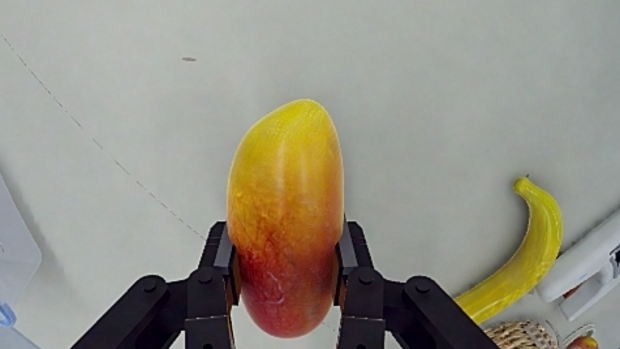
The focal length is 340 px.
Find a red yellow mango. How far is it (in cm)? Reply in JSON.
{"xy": [293, 186], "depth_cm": 10.2}
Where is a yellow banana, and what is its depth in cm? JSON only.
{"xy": [543, 211], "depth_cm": 18.6}
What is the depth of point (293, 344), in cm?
26.6
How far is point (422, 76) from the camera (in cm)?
17.2
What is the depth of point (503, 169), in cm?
19.6
